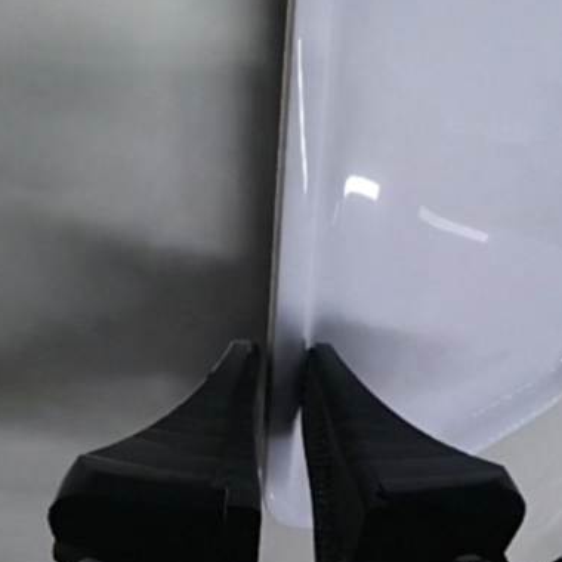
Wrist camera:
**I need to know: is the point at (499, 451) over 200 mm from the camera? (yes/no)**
yes

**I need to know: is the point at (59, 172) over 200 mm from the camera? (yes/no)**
no

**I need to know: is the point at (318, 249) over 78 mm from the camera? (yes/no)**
yes

